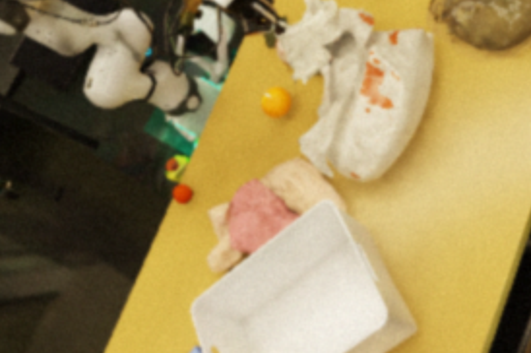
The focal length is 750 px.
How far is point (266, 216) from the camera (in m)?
1.653
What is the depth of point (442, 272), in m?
1.434
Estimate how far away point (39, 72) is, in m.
2.475
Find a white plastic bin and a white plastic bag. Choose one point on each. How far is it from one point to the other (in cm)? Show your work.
White plastic bin: at (318, 319), depth ~ 154.3 cm
White plastic bag: at (355, 123), depth ~ 153.5 cm
Difference in the image plane ~ 40.7 cm
Depth difference = 154.3 - 153.5 = 0.8 cm
Straight-line distance = sqrt(difference in the image plane**2 + depth difference**2) = sqrt(40.7**2 + 0.8**2) = 40.7 cm
